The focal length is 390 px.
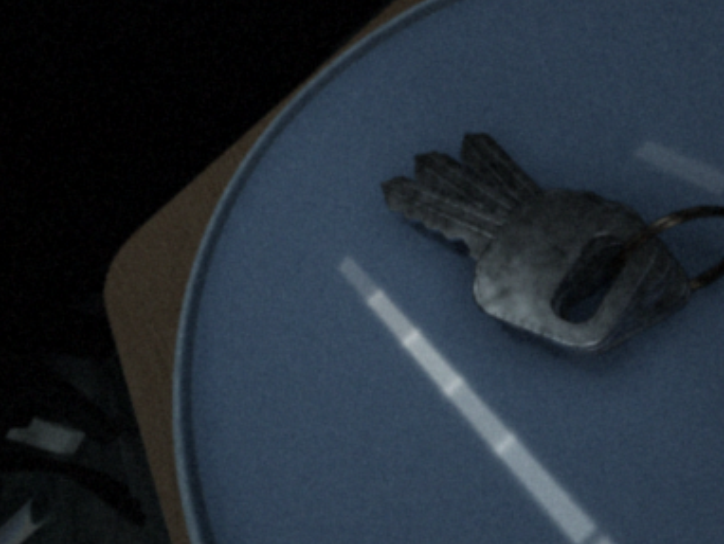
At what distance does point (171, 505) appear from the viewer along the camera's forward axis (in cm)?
13.1

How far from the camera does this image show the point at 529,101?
84 mm

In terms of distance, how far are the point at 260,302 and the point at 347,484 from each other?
0.045 metres

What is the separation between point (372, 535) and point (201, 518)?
0.117 feet

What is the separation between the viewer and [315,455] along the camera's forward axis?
75mm

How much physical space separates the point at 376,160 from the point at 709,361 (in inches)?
2.99

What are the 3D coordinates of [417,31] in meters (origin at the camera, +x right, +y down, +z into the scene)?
(0.016, -0.070, 0.109)

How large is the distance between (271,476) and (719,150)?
0.102 m

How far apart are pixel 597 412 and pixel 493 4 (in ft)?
0.336

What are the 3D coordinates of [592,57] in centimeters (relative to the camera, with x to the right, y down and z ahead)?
(5.1, -4.7, 8.2)

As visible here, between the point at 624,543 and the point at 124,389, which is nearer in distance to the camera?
the point at 624,543

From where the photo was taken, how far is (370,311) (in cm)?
8.2

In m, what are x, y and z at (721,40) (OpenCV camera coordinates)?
(0.070, -0.045, 0.071)

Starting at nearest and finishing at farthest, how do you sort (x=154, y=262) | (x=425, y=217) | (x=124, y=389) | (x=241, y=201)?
(x=425, y=217), (x=241, y=201), (x=154, y=262), (x=124, y=389)

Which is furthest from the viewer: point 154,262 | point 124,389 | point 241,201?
point 124,389

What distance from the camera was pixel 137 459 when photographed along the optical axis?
88.5cm

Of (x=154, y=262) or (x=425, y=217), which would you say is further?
(x=154, y=262)

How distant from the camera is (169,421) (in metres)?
0.144

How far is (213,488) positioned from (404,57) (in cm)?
11.6

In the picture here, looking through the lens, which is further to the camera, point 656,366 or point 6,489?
point 6,489

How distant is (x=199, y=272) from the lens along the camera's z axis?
105 mm

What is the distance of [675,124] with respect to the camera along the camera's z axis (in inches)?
2.72

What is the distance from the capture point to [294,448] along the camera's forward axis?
7.8cm
